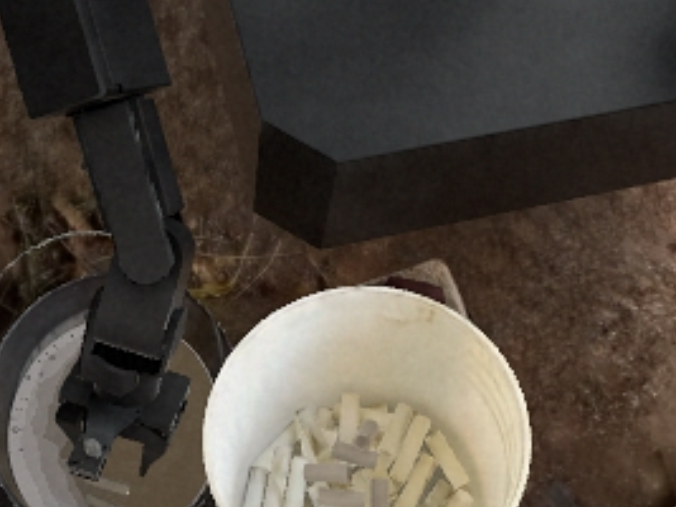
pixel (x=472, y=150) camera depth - 45.4 inches
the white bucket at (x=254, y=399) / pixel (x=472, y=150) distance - 13.1 inches
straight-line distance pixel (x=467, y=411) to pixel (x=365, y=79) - 13.4 inches
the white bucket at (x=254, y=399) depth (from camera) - 40.9 inches
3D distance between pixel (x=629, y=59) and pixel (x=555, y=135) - 4.5 inches
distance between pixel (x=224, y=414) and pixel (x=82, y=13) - 13.6 inches
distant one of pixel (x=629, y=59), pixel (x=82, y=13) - pixel (x=629, y=59)
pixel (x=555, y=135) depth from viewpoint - 46.1 inches
